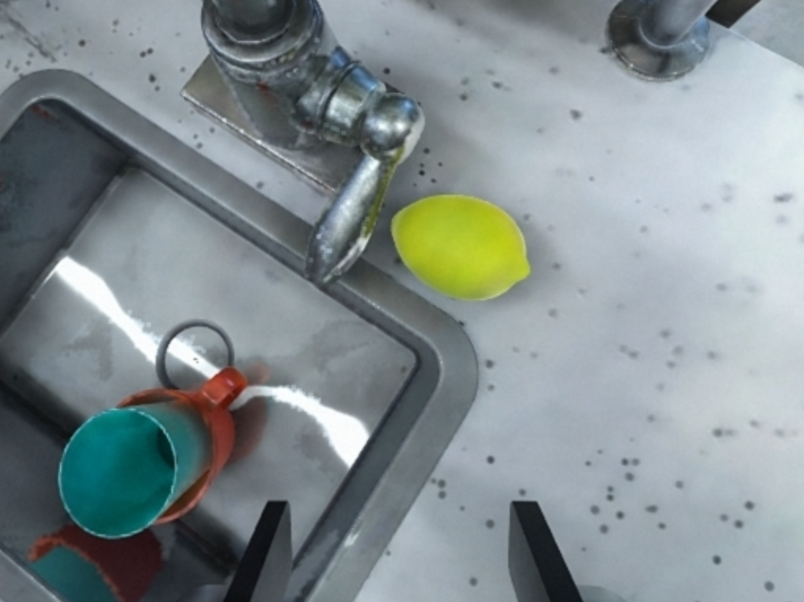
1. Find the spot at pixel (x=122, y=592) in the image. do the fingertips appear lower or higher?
In the image, the fingertips appear higher than the spot at pixel (x=122, y=592).
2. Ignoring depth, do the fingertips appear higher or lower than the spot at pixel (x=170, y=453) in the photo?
In the photo, the fingertips appear lower than the spot at pixel (x=170, y=453).
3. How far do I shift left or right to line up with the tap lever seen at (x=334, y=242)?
Around 0.9 inches left.
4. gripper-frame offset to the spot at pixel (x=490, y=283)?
In gripper coordinates, the offset from the fingertips to the spot at pixel (x=490, y=283) is 1.3 inches right, 2.5 inches up and 1.5 inches forward.
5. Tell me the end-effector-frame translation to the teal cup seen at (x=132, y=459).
Shift 5.1 inches left, 1.4 inches down and 3.6 inches forward.
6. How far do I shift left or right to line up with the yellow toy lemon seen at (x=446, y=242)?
Around 0.7 inches right.
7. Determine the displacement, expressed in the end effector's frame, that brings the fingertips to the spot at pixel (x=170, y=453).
Using the gripper's own axes, the move from the fingertips to the spot at pixel (x=170, y=453) is 4.7 inches left, 1.7 inches down and 4.3 inches forward.
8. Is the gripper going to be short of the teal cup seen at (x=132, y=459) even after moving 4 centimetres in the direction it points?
Yes
